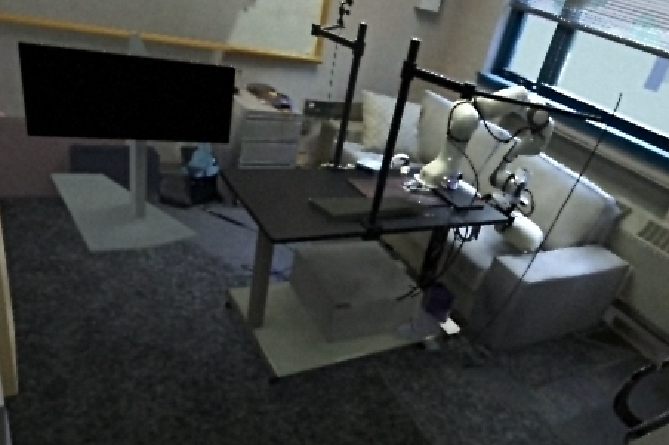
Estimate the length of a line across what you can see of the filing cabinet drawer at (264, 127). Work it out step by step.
True size ≈ 36.3 cm
Endpoints: (244, 126), (300, 129)
Apparent size = √((300 - 244)² + (129 - 126)²) = 56 px
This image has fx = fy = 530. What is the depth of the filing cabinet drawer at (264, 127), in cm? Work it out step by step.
Distance = focal length × true size / apparent size = 530 × 36.3 / 56 = 343.6 cm
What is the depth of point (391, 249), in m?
3.56
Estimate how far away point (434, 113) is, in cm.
401.7
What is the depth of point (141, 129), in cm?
155.2
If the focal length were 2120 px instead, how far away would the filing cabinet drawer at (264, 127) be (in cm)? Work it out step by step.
Distance = focal length × true size / apparent size = 2120 × 36.3 / 56 = 1374.2 cm
